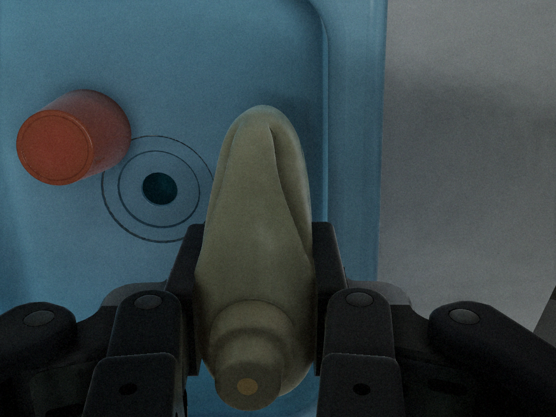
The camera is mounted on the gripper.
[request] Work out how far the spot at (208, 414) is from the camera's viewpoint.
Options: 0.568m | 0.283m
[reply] 0.283m
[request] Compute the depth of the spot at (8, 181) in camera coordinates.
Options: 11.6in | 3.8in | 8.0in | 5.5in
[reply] 11.6in
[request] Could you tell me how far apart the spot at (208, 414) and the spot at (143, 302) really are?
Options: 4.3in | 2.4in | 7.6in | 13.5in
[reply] 7.6in
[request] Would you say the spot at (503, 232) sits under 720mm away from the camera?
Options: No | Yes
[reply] Yes
